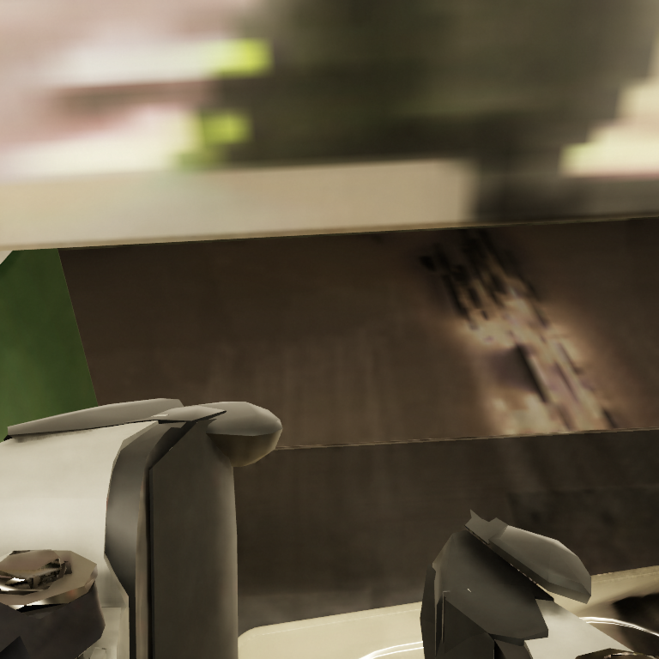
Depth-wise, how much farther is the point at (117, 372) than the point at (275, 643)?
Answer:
179 mm
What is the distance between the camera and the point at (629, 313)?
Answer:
446 mm
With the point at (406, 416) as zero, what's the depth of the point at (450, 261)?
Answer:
157 mm
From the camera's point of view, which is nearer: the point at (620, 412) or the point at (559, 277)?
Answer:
The point at (620, 412)
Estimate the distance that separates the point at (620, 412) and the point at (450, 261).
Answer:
195 mm
